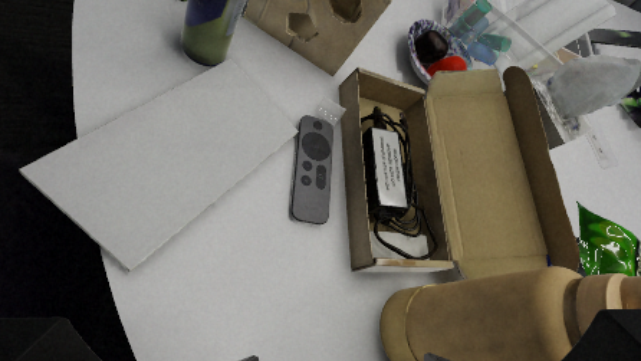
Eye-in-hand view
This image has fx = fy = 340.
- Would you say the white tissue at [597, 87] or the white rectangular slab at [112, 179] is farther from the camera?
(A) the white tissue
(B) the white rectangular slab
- (A)
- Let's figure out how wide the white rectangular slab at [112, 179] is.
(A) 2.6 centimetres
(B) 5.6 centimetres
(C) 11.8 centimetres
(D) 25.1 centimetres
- (C)
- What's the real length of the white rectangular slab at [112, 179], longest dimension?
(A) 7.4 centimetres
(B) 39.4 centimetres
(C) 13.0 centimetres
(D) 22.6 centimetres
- (D)
